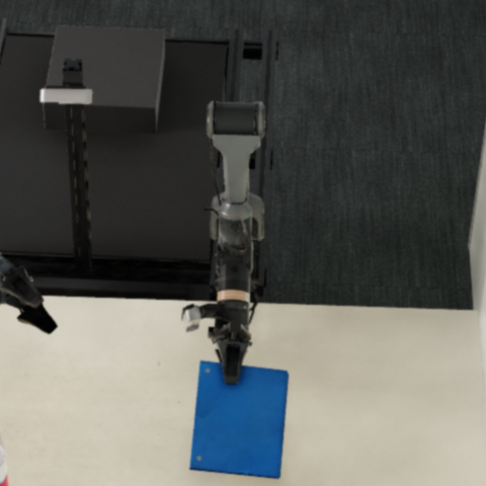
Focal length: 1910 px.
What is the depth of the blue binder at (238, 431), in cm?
329.9
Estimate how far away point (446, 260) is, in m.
4.72
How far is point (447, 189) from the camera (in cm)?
490.2
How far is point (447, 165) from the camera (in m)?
4.97
